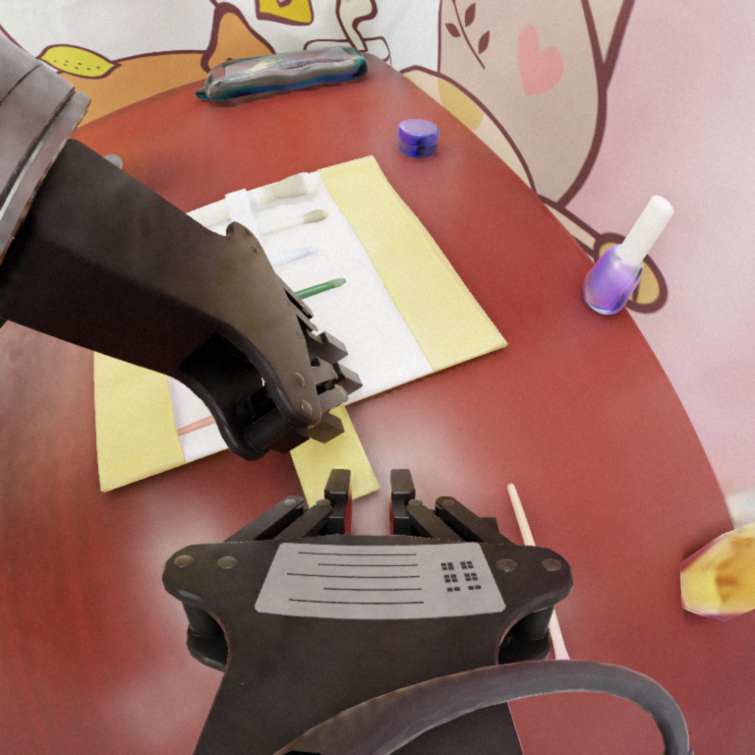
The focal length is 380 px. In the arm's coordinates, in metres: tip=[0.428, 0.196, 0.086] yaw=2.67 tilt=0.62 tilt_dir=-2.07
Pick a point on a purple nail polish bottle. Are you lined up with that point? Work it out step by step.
Purple nail polish bottle: pixel (614, 284)
Spot straight below the gripper: (370, 499)
Error right in the image ≈ 0.140 m
Error up in the image ≈ 0.110 m
Image right, in the arm's axes = (cos(yaw), sin(yaw)) = (cos(2.67), sin(2.67)) = (-0.891, 0.454)
Image up, in the arm's axes = (-sin(yaw), cos(yaw)) = (-0.454, -0.891)
Move = error right · image right + error up · image up = 0.140 · (-0.891, 0.454) + 0.110 · (-0.454, -0.891) = (-0.175, -0.034) m
Target = tip + move = (0.428, 0.196) + (-0.175, -0.034) = (0.253, 0.162) m
Distance to move = √((-0.175)² + (-0.034)²) = 0.178 m
Lined up (within 0.02 m)? 0.178 ≥ 0.02, so no
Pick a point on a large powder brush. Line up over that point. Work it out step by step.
Large powder brush: pixel (267, 195)
Spot straight below the gripper: (370, 499)
Error right in the image ≈ -0.074 m
Error up in the image ≈ 0.193 m
Image right, in the arm's axes = (cos(yaw), sin(yaw)) = (cos(2.67), sin(2.67)) = (-0.891, 0.454)
Image up, in the arm's axes = (-sin(yaw), cos(yaw)) = (-0.454, -0.891)
Move = error right · image right + error up · image up = -0.074 · (-0.891, 0.454) + 0.193 · (-0.454, -0.891) = (-0.022, -0.206) m
Target = tip + move = (0.428, 0.196) + (-0.022, -0.206) = (0.406, -0.010) m
Distance to move = √((-0.022)² + (-0.206)²) = 0.207 m
Lined up to begin with (within 0.02 m)? 0.207 ≥ 0.02, so no
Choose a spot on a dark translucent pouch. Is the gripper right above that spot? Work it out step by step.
Dark translucent pouch: pixel (266, 80)
Spot straight below the gripper: (370, 499)
Error right in the image ≈ -0.126 m
Error up in the image ≈ 0.427 m
Image right, in the arm's axes = (cos(yaw), sin(yaw)) = (cos(2.67), sin(2.67)) = (-0.891, 0.454)
Image up, in the arm's axes = (-sin(yaw), cos(yaw)) = (-0.454, -0.891)
Move = error right · image right + error up · image up = -0.126 · (-0.891, 0.454) + 0.427 · (-0.454, -0.891) = (-0.082, -0.438) m
Target = tip + move = (0.428, 0.196) + (-0.082, -0.438) = (0.346, -0.242) m
Distance to move = √((-0.082)² + (-0.438)²) = 0.446 m
Lined up (within 0.02 m)? 0.446 ≥ 0.02, so no
